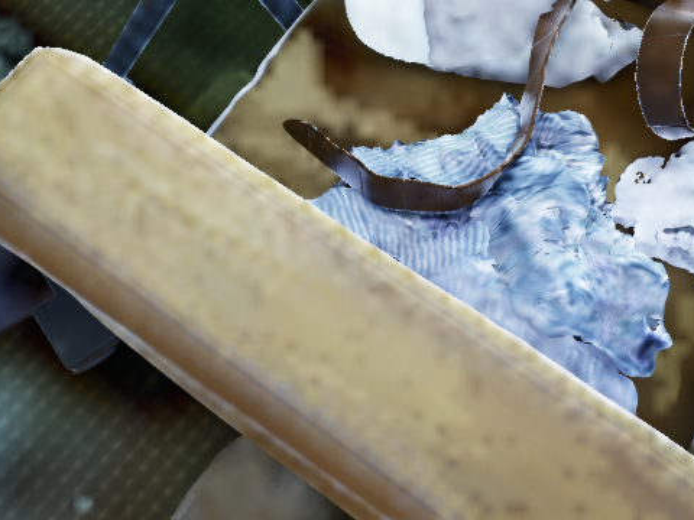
1. the depth at the brown belt at [662, 26]?
Roughly 516 mm.
2. Of pixel [372, 10] and pixel [252, 188], which lies nearer to the camera?
It looks like pixel [252, 188] is nearer.
3. Q: distance between pixel [125, 457] and the brown belt at [662, 26]?
851 mm or so.
